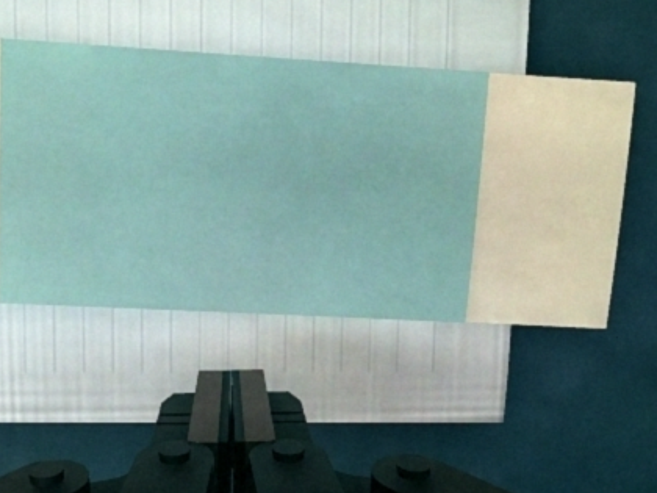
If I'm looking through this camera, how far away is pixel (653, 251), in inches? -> 9.0 in.
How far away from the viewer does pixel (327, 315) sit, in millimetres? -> 208 mm.
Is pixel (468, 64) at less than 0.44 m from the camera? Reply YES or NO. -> YES.
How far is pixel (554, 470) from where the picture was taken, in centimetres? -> 22.7 cm.
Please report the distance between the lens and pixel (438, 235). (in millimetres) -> 210 mm.
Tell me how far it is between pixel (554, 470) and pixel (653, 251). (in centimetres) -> 7.1 cm.
